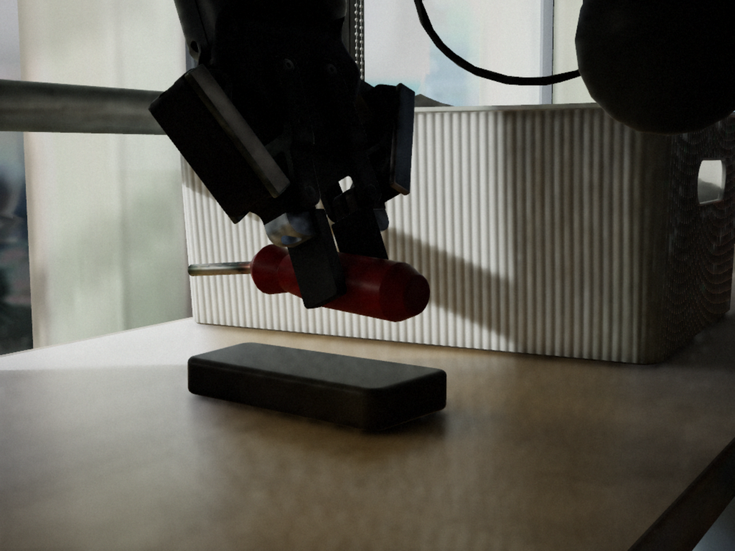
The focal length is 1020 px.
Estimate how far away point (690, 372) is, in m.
0.607
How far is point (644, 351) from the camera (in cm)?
62.3
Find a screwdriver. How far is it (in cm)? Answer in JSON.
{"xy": [392, 280], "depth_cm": 41.0}
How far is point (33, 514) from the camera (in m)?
0.368
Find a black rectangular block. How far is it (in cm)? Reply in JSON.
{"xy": [382, 384], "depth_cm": 48.3}
